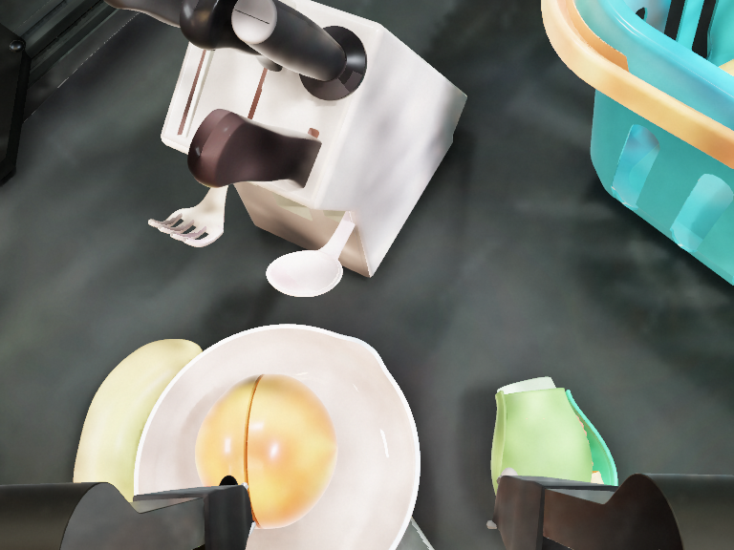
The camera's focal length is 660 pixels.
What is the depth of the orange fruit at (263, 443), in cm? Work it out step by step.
Real span: about 5.4 cm
Edge pixels: (215, 402), (323, 493)
Span in the image = sqrt((323 - 215)^2 + (493 - 402)^2) = 141 px
Distance = focal length * real span / span in the image = 660 * 5.4 / 141 = 25.3 cm
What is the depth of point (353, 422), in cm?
29.2
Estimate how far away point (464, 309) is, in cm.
31.3
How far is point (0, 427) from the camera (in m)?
0.31
